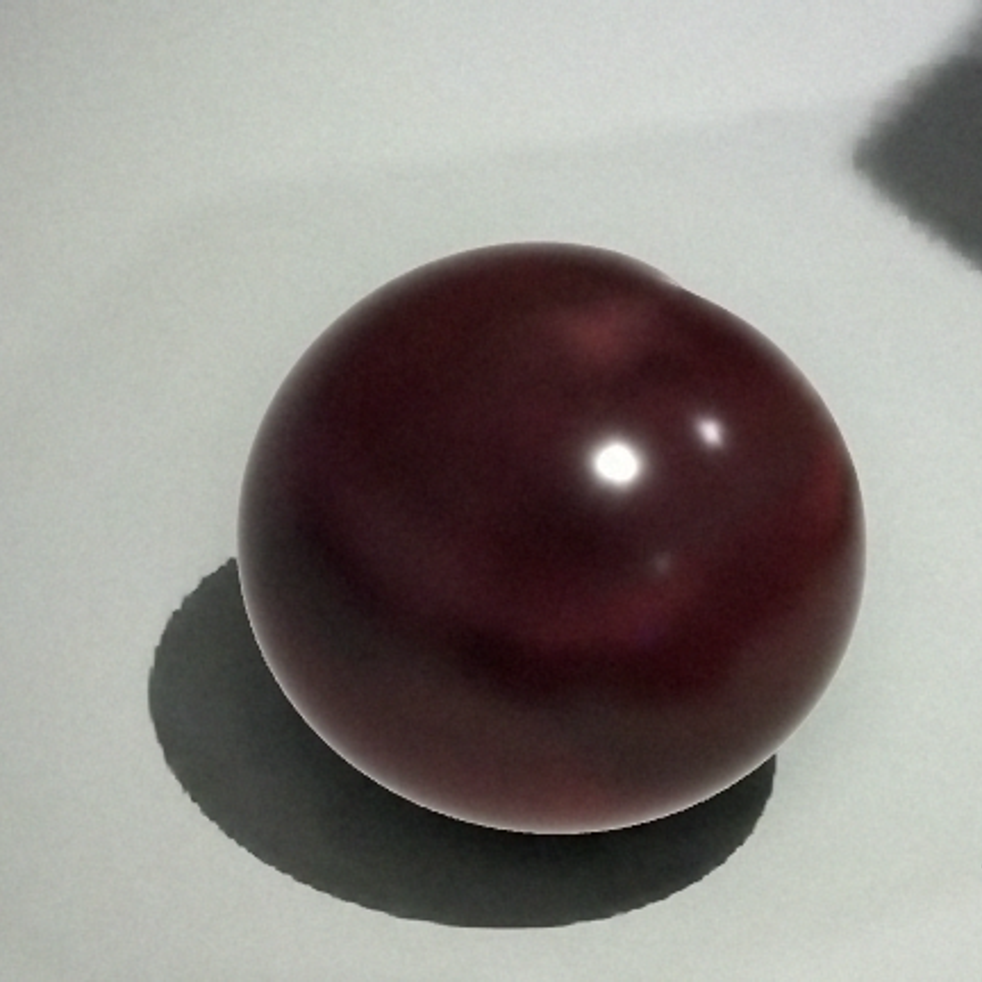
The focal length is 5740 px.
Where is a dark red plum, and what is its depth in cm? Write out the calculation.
Position in the image: (637, 508)
Edge pixels: (279, 385), (818, 702)
Span in pixels = sqrt((818 - 279)^2 + (702 - 385)^2) = 625 px
Real span: about 5.3 cm
Depth = focal length * real span / span in pixels = 5740 * 5.3 / 625 = 48.7 cm
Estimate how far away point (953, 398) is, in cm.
55.6
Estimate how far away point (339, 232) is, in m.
0.56
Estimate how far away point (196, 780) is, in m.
0.50
